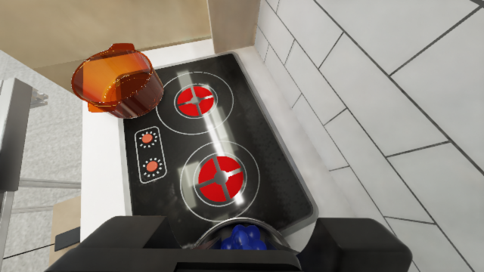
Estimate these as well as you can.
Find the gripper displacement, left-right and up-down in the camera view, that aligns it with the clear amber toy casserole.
0.185 m left and 0.153 m up.
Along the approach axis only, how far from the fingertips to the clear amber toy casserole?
About 0.105 m.
